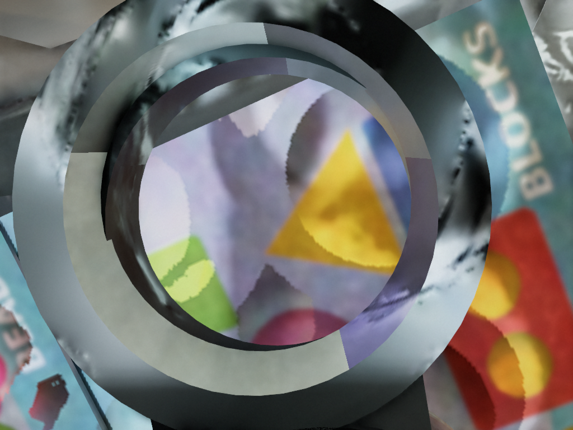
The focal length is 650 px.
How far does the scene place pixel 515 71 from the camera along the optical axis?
0.478ft

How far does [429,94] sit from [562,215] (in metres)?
0.09

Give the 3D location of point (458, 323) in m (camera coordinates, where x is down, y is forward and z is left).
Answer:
(0.014, 0.081, -0.021)

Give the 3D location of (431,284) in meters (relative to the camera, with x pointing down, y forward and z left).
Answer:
(0.009, 0.080, -0.018)

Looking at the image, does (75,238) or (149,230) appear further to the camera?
(149,230)

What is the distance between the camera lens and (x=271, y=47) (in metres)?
0.09

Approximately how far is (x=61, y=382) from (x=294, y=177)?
77 mm

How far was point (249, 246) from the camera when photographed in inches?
6.11

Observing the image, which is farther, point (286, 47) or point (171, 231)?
point (171, 231)

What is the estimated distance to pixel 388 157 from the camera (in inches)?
5.91

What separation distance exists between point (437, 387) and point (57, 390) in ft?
0.31

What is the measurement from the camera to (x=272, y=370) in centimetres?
8.9

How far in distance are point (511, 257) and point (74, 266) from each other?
0.11 meters

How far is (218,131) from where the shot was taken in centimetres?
15.1

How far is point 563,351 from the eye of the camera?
6.18 inches

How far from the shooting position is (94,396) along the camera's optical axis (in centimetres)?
16.4
